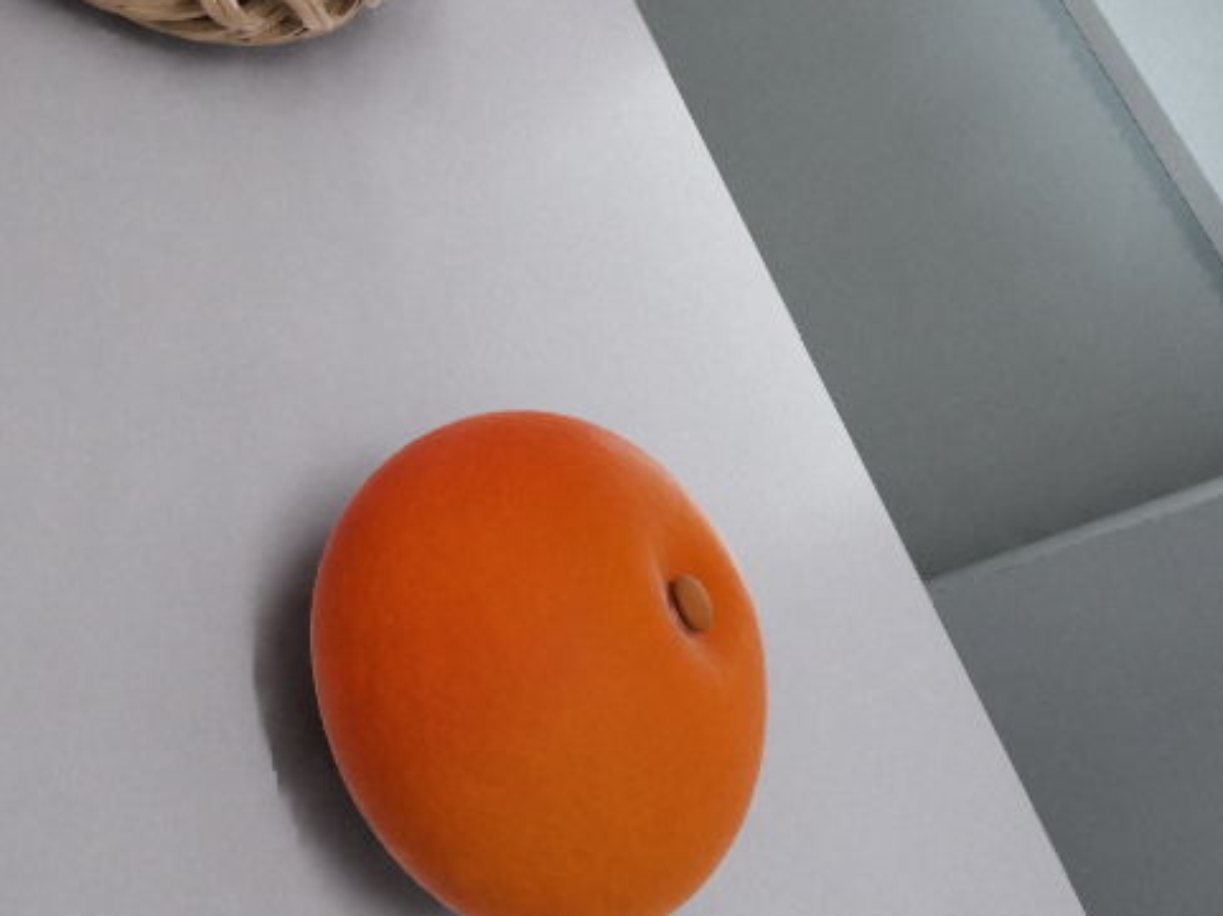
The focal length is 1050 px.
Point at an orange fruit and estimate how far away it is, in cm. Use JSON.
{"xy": [596, 767], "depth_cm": 12.2}
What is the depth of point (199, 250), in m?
0.178
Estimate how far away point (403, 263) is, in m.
0.224
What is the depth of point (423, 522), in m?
0.132
